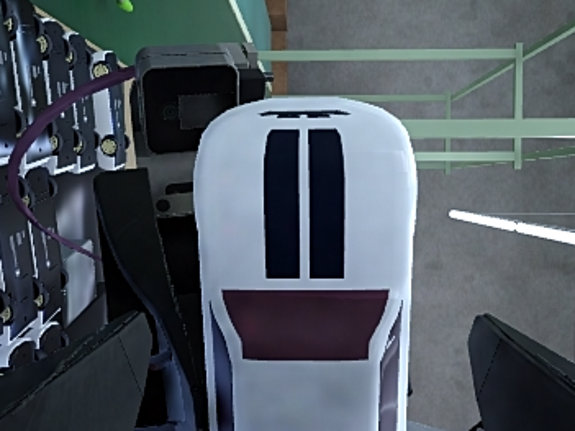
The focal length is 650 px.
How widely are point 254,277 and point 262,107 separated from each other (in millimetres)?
41

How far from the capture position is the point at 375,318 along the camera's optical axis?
6.12 inches

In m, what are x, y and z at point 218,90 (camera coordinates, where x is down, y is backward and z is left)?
(-0.053, -0.277, 0.029)

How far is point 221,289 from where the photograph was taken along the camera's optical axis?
0.522 feet

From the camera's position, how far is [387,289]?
0.16m

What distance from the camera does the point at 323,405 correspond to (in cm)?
15.4

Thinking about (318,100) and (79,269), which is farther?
(79,269)

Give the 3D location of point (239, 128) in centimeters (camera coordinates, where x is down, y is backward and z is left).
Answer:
(-2.0, -15.1, 1.1)

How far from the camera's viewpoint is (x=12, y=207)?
470 millimetres

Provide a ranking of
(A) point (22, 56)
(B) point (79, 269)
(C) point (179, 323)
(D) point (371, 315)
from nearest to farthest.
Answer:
1. (D) point (371, 315)
2. (C) point (179, 323)
3. (A) point (22, 56)
4. (B) point (79, 269)

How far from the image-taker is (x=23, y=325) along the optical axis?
0.48 meters

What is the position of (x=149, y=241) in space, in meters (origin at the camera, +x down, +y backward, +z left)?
(0.010, -0.237, 0.050)

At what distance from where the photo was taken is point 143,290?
21.3 cm

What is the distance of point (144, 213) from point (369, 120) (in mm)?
122

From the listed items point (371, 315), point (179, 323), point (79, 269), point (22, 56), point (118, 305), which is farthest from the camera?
point (79, 269)

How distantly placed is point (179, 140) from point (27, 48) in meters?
0.27

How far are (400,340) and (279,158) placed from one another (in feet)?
0.18

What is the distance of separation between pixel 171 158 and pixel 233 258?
0.466 feet

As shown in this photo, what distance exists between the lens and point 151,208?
9.75 inches

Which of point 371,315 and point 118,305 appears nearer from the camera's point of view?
point 371,315

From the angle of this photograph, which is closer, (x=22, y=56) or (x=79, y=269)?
(x=22, y=56)

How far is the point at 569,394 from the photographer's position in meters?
0.09

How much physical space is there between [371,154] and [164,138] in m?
0.15
